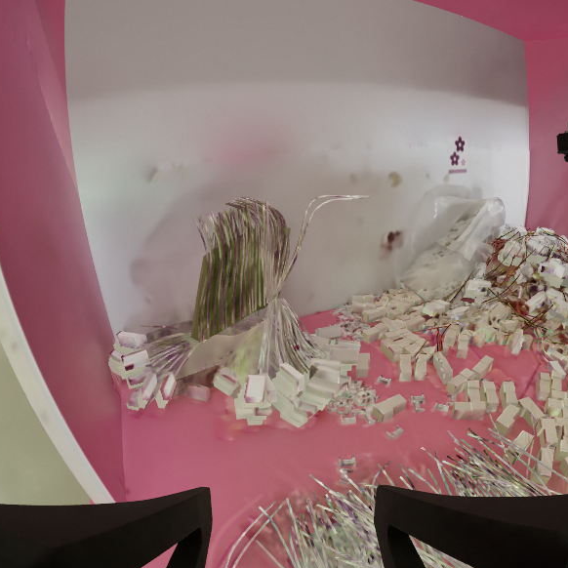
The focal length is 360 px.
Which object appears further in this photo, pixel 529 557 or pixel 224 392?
pixel 224 392

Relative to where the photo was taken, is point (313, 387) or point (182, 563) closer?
point (182, 563)

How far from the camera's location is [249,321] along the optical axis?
35.6 centimetres

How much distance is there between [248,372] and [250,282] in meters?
0.076

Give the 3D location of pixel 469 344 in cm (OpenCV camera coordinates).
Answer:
(18.2, 6.1, 31.8)

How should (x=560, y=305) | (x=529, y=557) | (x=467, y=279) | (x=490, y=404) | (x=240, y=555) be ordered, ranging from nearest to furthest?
(x=529, y=557), (x=240, y=555), (x=490, y=404), (x=560, y=305), (x=467, y=279)

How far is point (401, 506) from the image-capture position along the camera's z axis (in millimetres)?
71

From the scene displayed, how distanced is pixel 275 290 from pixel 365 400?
108 millimetres

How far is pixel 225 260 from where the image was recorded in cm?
23.2

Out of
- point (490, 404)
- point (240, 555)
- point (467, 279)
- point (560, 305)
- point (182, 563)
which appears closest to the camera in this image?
point (182, 563)

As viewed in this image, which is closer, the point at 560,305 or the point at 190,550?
the point at 190,550

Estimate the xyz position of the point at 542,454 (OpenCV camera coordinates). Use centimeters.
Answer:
(16.8, 11.5, 17.5)

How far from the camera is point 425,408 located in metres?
0.247

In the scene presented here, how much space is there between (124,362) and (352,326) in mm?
222

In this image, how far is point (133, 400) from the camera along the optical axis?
0.847 ft

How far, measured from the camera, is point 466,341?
306 mm

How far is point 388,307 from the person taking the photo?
1.256ft

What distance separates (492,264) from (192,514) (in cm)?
45.4

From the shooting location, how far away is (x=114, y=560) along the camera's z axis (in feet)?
0.120

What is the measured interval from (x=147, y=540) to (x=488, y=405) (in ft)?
0.850

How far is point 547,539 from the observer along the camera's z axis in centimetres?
2.6

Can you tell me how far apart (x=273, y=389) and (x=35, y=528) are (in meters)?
0.199

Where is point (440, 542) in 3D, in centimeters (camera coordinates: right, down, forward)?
(2.9, 4.9, 5.1)
